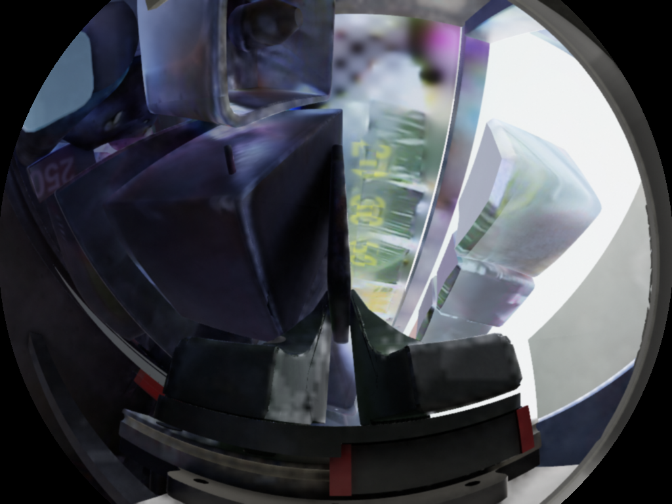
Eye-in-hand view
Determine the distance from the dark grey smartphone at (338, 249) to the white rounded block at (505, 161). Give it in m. 0.176 m
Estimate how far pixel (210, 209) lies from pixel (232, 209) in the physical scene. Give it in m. 0.013 m
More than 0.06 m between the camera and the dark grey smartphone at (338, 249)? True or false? true
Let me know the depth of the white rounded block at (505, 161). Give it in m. 0.158 m
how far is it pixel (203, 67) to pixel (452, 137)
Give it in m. 0.355 m
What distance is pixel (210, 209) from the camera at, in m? 0.092 m
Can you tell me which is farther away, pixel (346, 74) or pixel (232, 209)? pixel (346, 74)
